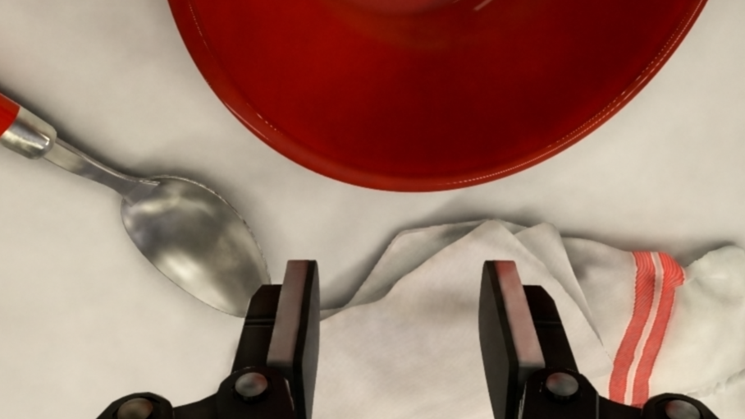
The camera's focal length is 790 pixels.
the small spoon at pixel (170, 221) left or right of hand = left
point (489, 121) lateral side vs the fingertips = right
left or right from the fingertips to point (665, 225) = right
jaw tip to point (376, 384) distance = 17 cm
axial distance tip to the small spoon at pixel (170, 221) = 10 cm
point (489, 121) approach depth from the jaw tips = 9 cm
